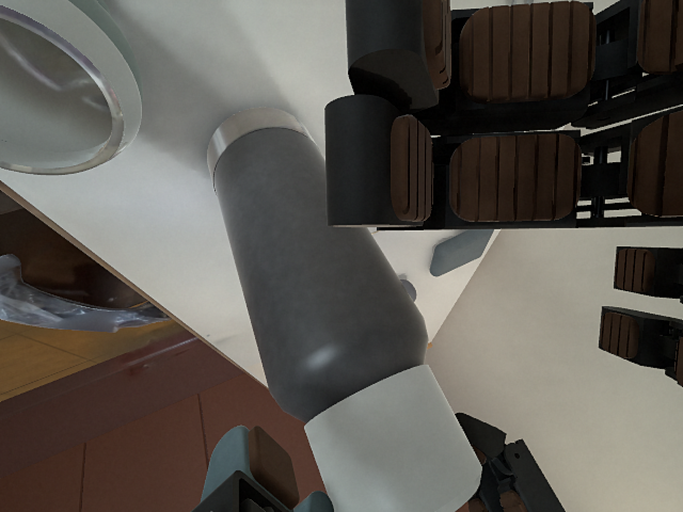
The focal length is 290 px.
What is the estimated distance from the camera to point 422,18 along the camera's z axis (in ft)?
0.135

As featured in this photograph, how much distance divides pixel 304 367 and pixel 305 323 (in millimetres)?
18

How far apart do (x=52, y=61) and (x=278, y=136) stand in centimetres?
11.4

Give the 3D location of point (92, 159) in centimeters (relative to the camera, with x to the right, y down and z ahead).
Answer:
(-11.9, -4.6, 13.9)

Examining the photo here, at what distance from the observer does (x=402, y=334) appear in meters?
0.133

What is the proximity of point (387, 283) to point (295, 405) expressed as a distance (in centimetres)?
7.3

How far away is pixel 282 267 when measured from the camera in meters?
0.149

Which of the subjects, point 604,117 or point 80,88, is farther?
point 80,88

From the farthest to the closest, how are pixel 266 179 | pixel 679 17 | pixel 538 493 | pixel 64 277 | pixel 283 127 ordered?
pixel 64 277, pixel 283 127, pixel 266 179, pixel 538 493, pixel 679 17

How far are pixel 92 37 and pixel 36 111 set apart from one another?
51 millimetres

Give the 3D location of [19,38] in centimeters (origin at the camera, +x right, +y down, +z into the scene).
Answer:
(-12.9, -8.7, 11.7)

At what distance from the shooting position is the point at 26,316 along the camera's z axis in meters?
0.698

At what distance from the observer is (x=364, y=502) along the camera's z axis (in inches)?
4.31

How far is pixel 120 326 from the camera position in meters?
0.852

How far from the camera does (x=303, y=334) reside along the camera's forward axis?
130 millimetres

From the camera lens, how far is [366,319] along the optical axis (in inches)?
5.09

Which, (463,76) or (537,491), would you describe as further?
(537,491)
